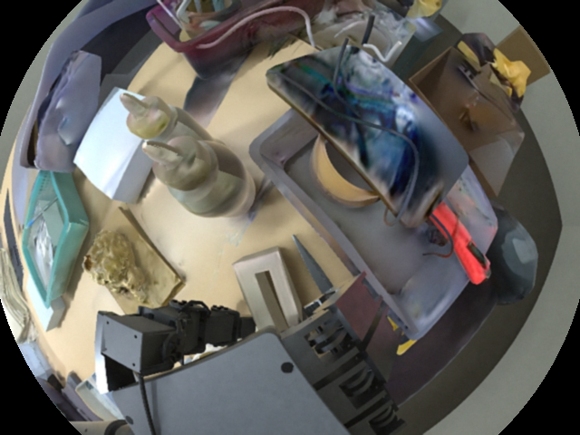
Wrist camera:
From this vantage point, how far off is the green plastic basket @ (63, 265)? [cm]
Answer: 18.9 centimetres
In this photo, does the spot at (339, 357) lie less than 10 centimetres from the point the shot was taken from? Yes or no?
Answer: yes
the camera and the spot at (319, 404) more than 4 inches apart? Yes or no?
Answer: no
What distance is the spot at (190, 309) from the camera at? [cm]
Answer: 12.2 centimetres
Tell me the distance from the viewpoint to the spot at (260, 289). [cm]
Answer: 16.9 centimetres
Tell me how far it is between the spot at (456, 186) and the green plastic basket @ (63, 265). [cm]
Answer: 58.5 centimetres
